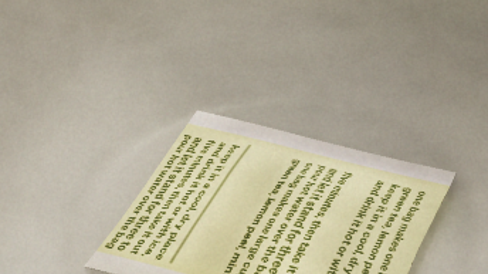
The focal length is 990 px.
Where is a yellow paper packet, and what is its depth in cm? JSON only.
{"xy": [267, 234], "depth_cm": 20.9}
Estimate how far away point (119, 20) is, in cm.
25.4
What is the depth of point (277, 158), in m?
0.228
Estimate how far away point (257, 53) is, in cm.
25.5
